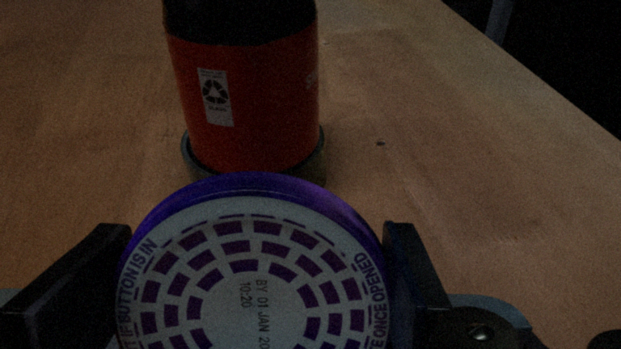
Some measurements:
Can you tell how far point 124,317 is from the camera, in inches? 3.9 inches.
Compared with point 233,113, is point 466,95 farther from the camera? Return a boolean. True
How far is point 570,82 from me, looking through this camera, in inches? 26.1 inches.
